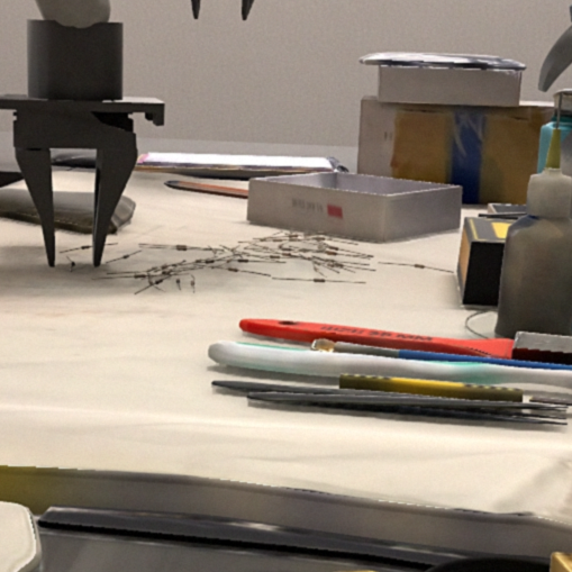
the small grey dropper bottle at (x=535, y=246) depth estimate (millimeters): 637
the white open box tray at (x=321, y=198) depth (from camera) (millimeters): 987
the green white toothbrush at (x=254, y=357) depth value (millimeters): 562
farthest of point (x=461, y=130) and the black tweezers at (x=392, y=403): point (x=461, y=130)
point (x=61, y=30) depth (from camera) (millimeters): 757
